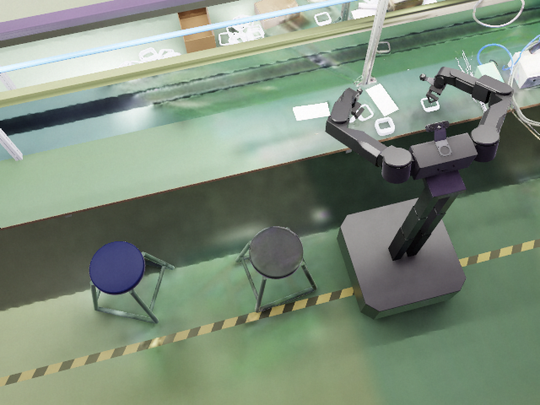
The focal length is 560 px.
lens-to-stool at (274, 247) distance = 10.1 ft
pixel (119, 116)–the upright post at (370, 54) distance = 4.5 ft
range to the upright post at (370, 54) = 9.4 ft
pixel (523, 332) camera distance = 10.9 ft
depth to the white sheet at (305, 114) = 10.0 ft
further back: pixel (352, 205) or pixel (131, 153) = pixel (352, 205)
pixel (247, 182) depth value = 12.3 ft
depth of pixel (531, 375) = 10.6 ft
